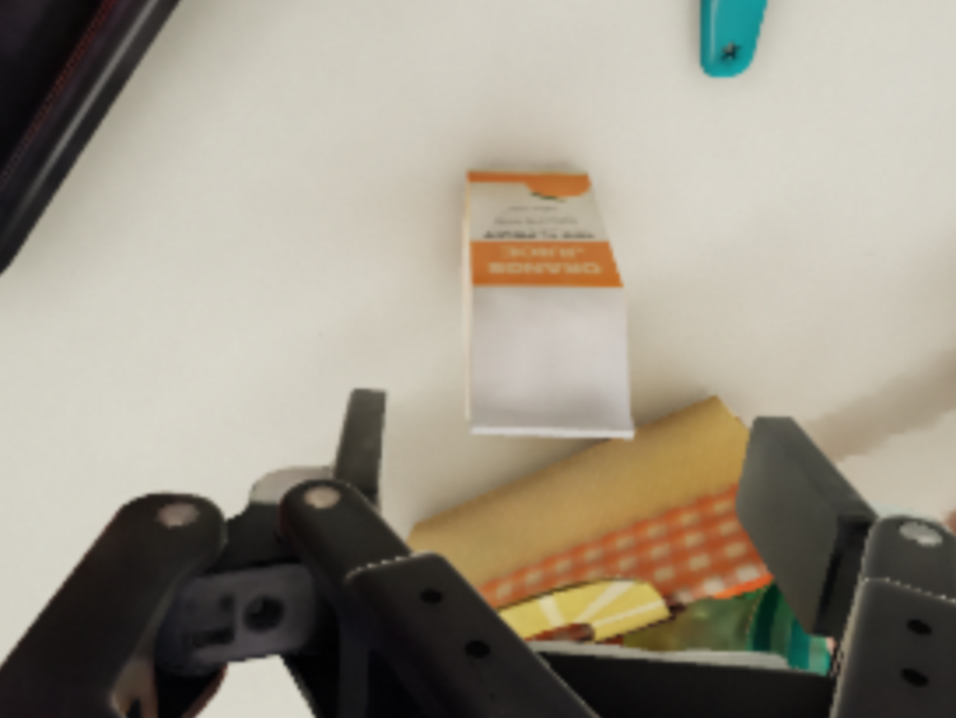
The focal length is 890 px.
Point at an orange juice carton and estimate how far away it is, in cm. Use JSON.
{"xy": [534, 222], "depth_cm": 24.9}
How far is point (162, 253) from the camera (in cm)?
30.2
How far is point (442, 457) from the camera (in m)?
0.35
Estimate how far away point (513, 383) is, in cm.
21.2
